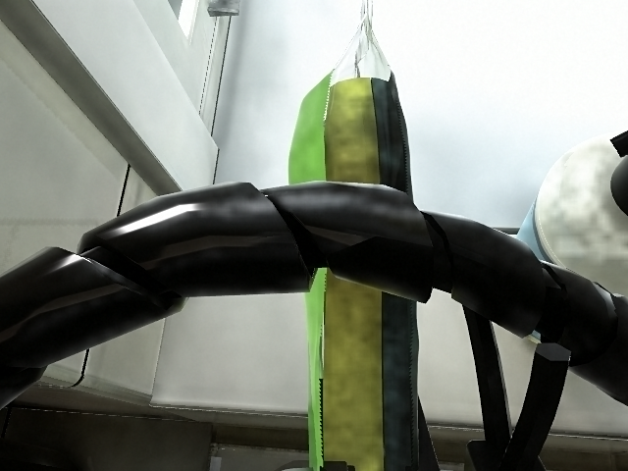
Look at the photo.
whats closer to the camera the surface at (464, 266) or the surface at (202, 57)
The surface at (464, 266).
Report the point-to-point distance between the surface at (202, 57) and the surface at (58, 253). Measure in centimeters.
34.2 centimetres.
what is distance of the surface at (403, 229) to the camera
Measure in centimeters.
6.1 centimetres.
Tell me which of the surface at (236, 148) and the surface at (58, 253) sits nearer to the lens.
The surface at (58, 253).
How far from the camera would you say the surface at (228, 74) is? Measure in centimeters.
40.3 centimetres.
Please report the distance between the lens and the surface at (553, 291). Measure in centimeters.
7.0 centimetres.
